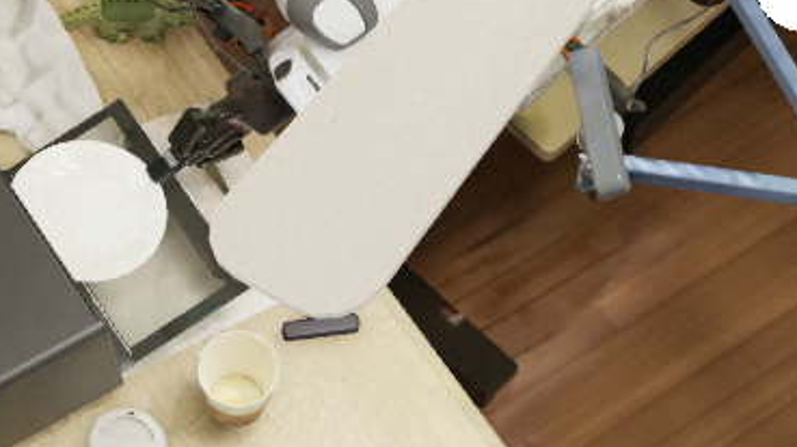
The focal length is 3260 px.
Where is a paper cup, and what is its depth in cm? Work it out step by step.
Location: (223, 376)
Opposite edges: (196, 357), (271, 394)
Apparent span = sqrt((271 - 196)**2 + (394 - 357)**2) = 84 px
Physical span ~ 9.1 cm
Distance = focal length * physical span / apparent span = 3260 * 9.1 / 84 = 353.2 cm
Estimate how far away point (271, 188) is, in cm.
212.6
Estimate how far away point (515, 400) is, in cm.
460.4
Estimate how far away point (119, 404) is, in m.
3.590
